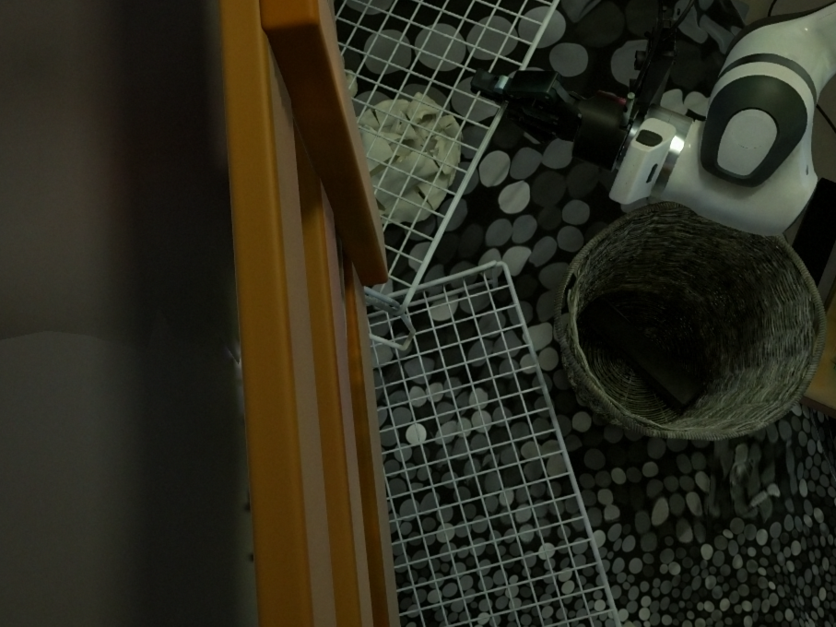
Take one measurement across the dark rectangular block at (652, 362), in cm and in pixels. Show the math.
Real size ~ 17.7 cm
Endpoints: (592, 306), (692, 398)
Size in the image = sqrt((692 - 592)**2 + (398 - 306)**2) = 136 px
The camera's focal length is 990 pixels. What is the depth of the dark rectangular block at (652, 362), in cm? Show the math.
Distance = focal length * real size / size in the image = 990 * 17.7 / 136 = 128.8 cm
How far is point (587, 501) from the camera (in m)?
1.301
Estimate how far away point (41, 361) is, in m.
0.503
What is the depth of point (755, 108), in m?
0.896
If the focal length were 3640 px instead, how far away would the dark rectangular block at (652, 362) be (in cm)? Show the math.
Distance = focal length * real size / size in the image = 3640 * 17.7 / 136 = 473.7 cm
